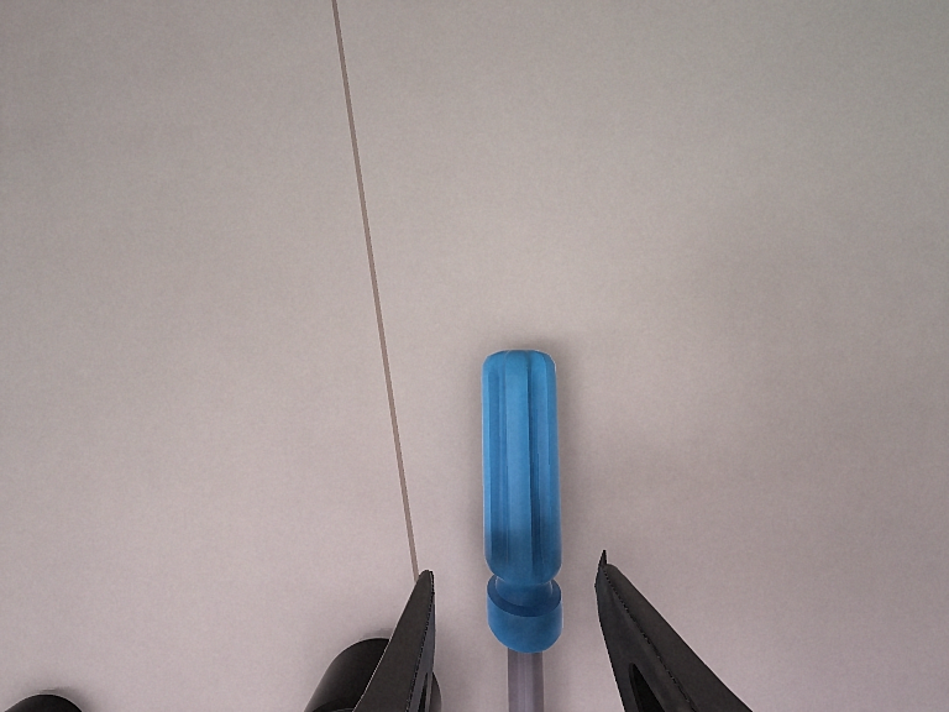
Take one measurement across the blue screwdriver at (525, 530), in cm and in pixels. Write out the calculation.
Real size ≈ 2.4 cm
Opposite edges: (483, 531), (560, 530)
Apparent size = √((560 - 483)² + (531 - 530)²) = 77 px
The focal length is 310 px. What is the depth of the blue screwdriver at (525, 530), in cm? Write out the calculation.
Depth = focal length × real size / apparent size = 310 × 2.4 / 77 = 9.7 cm
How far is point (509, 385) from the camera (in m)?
0.093
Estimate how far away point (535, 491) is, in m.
0.093
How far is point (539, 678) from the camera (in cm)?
9.4
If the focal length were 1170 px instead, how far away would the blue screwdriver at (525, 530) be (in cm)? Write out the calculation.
Depth = focal length × real size / apparent size = 1170 × 2.4 / 77 = 36.5 cm
